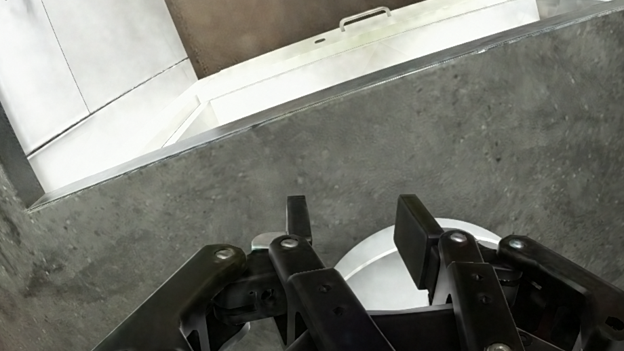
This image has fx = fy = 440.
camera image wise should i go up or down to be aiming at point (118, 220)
Down, as the camera sees it.
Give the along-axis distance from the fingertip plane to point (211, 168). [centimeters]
Roughly 12.6 cm ahead of the tips.
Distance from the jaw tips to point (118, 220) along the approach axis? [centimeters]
Approx. 13.2 cm.
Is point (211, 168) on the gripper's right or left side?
Left.
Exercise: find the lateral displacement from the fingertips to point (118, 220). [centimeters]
Roughly 15.0 cm left for point (118, 220).
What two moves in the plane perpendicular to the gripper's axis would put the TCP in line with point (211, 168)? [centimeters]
It's 7.4 cm left and 2.4 cm down.
